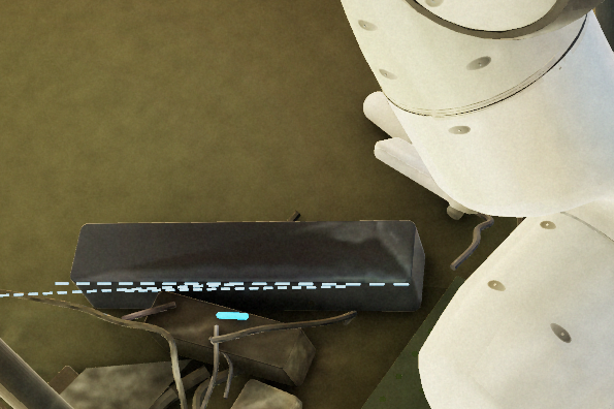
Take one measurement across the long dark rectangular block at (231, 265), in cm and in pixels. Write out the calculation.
Actual span ≈ 33.7 cm
Endpoints: (72, 265), (424, 265)
Apparent span = 424 - 72 = 352 px
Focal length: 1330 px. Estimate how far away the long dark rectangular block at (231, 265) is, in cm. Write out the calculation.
Distance = focal length × actual span / apparent span = 1330 × 33.7 / 352 = 127.3 cm
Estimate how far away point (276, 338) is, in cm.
119.6
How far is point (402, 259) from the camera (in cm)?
118.6
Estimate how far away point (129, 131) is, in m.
1.42
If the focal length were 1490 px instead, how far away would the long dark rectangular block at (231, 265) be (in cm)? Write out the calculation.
Distance = focal length × actual span / apparent span = 1490 × 33.7 / 352 = 142.7 cm
